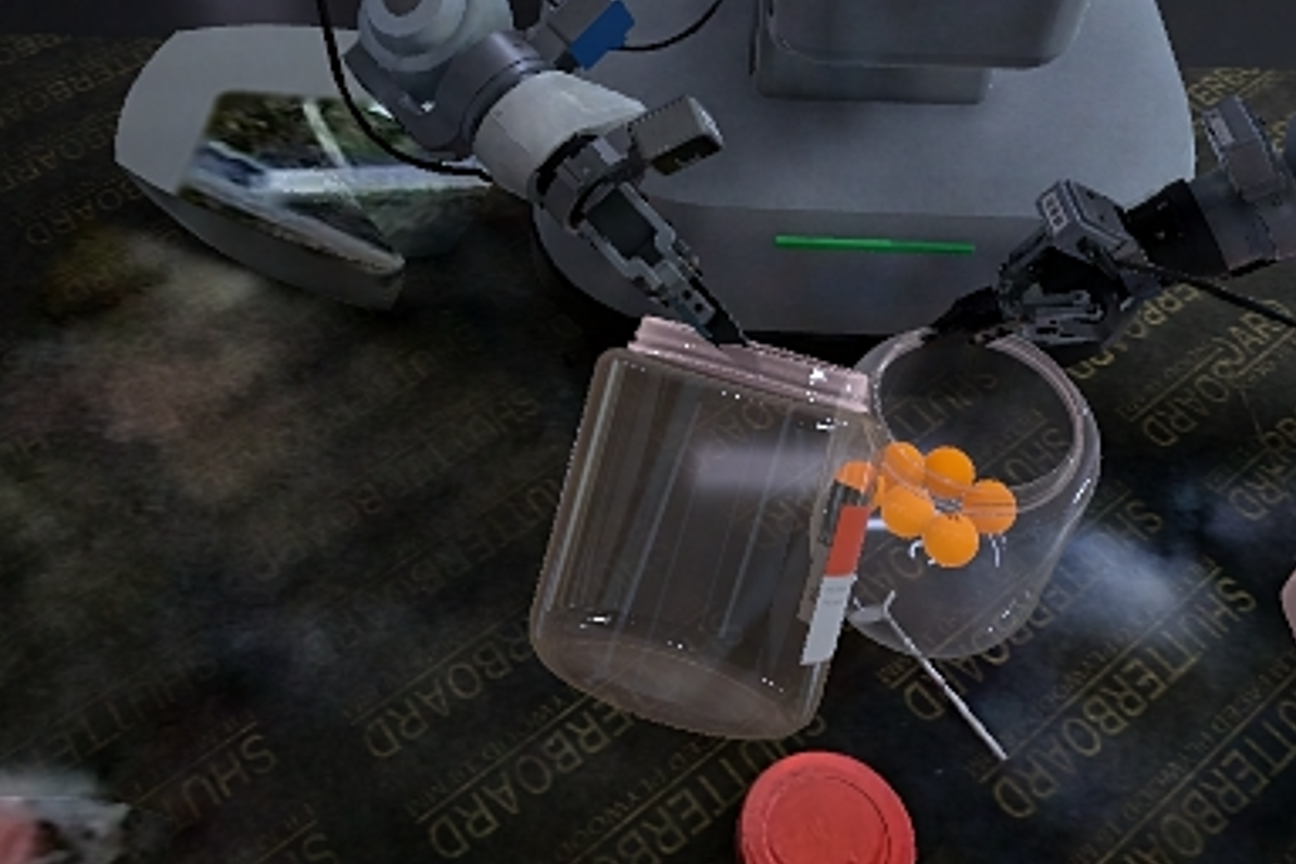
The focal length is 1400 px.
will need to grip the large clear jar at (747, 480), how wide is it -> 17.0 cm
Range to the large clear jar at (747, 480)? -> 74.8 cm
